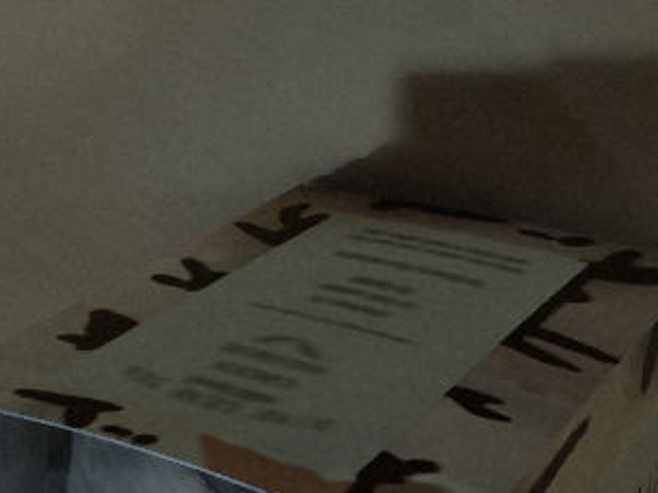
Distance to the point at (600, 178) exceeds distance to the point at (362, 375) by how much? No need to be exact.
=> about 5 centimeters
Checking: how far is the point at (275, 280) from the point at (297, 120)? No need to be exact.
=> about 6 centimeters
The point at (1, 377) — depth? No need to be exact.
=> about 20 centimeters
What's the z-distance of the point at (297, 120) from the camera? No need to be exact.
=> about 28 centimeters
